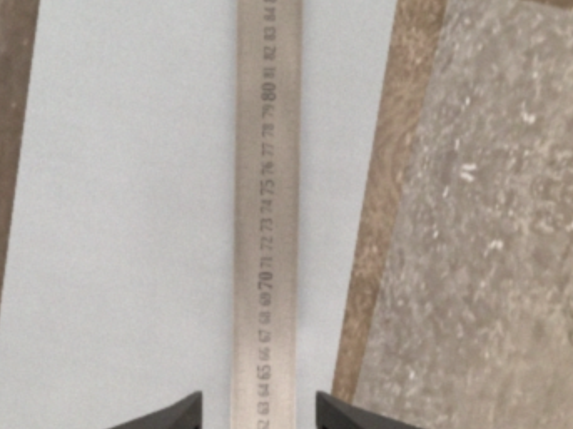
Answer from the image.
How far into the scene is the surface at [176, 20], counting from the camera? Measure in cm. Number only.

22.0

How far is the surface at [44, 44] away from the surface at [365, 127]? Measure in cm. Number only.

17.6

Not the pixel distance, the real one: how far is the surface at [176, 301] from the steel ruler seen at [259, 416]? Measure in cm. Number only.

7.8

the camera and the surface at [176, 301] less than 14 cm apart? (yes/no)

no

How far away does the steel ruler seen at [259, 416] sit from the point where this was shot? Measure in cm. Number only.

24.2

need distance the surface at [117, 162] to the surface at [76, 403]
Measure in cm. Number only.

13.4

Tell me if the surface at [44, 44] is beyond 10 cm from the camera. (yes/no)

yes

